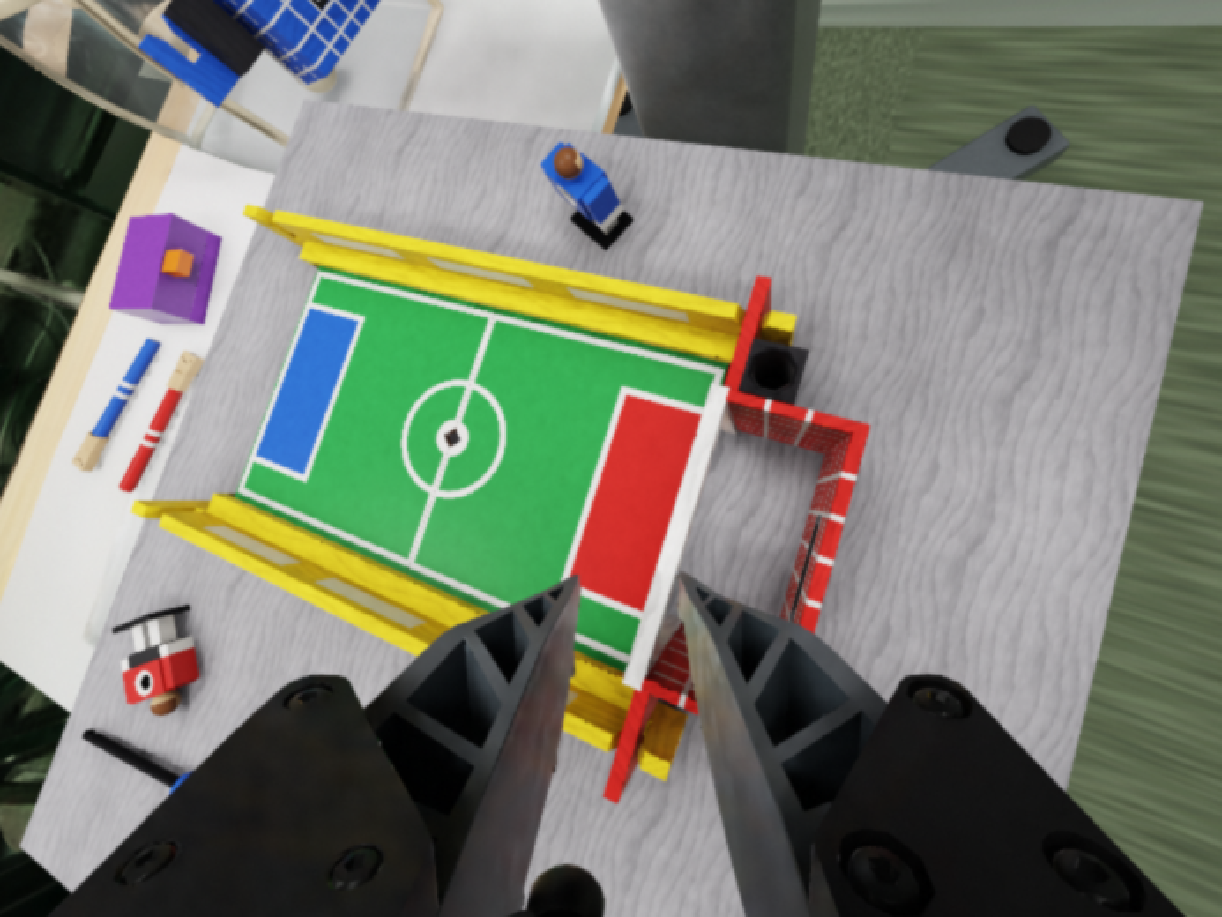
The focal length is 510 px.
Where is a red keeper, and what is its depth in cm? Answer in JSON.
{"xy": [156, 656], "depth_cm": 26.0}
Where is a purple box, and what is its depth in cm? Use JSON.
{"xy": [156, 284], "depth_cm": 48.2}
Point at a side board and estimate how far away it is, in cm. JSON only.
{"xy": [312, 565], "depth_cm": 23.7}
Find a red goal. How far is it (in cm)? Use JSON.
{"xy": [759, 390], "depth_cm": 17.8}
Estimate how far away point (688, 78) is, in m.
0.34
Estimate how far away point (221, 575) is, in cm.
27.7
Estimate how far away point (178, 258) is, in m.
0.48
